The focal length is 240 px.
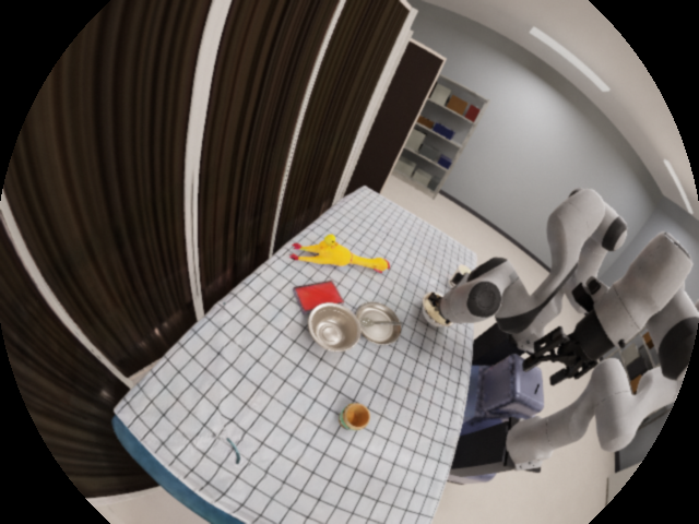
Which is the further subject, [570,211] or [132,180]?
[570,211]

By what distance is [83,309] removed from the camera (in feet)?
1.257

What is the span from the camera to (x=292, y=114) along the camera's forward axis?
741 millimetres

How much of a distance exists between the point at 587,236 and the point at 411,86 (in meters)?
1.877

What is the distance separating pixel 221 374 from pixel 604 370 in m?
0.903

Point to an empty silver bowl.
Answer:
(338, 331)

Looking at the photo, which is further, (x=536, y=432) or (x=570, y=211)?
(x=536, y=432)

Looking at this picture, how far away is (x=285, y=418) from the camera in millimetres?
414

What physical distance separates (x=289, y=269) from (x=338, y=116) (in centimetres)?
77.0

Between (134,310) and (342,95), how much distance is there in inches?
46.26

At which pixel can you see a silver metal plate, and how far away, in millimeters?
(382, 333), 649 millimeters

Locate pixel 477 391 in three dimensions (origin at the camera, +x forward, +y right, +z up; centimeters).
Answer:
(77.6, 50.5, -50.9)

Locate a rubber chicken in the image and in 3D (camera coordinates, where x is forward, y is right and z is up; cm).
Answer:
(334,254), at (72.4, -4.4, 2.1)

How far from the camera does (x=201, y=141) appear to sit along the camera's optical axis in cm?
44.9

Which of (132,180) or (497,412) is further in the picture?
(497,412)

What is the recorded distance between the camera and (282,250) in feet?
2.410

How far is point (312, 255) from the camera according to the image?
30.24 inches

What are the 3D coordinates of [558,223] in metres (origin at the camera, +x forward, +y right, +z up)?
(0.400, 0.466, 0.086)

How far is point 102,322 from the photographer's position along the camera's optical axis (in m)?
0.465

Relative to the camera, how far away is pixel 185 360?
0.410 meters
